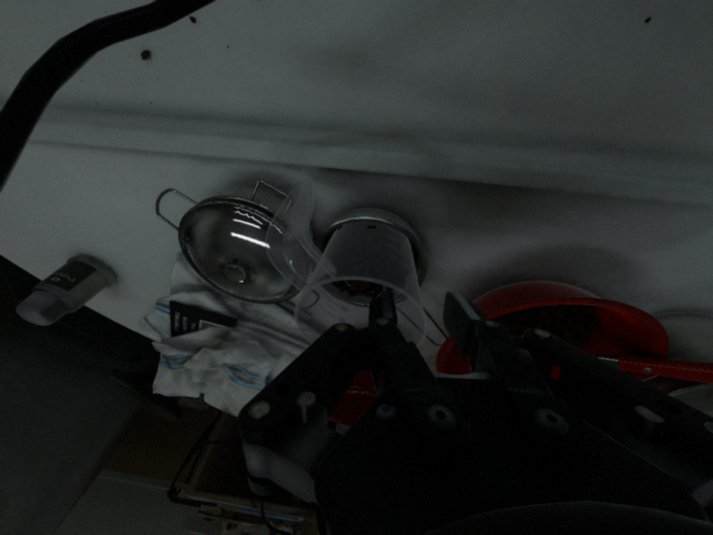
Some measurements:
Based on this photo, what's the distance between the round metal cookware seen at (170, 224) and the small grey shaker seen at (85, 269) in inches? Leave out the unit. 6.9
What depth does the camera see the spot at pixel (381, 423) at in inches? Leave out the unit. 2.9
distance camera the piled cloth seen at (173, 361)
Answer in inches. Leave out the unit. 11.5
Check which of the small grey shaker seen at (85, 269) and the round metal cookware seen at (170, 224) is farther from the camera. small grey shaker
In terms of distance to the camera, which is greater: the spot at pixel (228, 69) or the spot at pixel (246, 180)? spot at pixel (246, 180)
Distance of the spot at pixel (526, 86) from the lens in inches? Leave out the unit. 5.6
